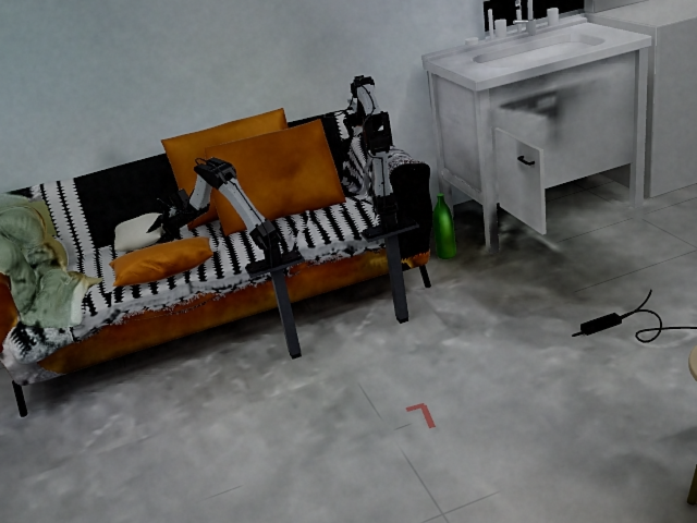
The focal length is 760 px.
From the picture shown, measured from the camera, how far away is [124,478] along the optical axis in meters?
2.497

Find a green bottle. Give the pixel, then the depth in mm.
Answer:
(441, 236), 3423 mm

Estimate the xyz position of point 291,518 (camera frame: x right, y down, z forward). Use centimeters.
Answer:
(-16.9, 75.7, 223.6)

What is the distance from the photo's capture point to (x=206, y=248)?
2.845 metres

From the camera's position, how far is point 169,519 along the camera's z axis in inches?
90.83

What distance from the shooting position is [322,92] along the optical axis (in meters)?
3.491

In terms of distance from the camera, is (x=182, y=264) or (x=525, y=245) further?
(x=525, y=245)

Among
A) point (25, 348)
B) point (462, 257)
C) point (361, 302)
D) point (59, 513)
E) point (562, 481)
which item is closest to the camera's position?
point (562, 481)

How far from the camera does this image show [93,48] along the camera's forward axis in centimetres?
308.9

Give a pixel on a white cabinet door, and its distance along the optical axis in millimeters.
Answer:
(520, 175), 3095 millimeters

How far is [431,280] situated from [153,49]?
60.56 inches

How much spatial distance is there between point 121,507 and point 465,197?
2358 millimetres

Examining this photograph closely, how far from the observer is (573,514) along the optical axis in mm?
2090

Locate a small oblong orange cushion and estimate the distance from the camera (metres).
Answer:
(150, 263), 2.796 metres

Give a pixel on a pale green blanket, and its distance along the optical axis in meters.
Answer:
[28,238], 2.859 meters

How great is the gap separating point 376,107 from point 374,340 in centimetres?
91.3

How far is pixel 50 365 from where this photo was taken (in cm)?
280.3

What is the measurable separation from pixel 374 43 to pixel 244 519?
2.192 metres

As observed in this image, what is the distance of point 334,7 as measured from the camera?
3353mm

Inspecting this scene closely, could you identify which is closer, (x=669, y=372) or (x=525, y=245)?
(x=669, y=372)

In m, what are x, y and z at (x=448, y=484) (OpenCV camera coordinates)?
(0.297, 0.664, 2.260)
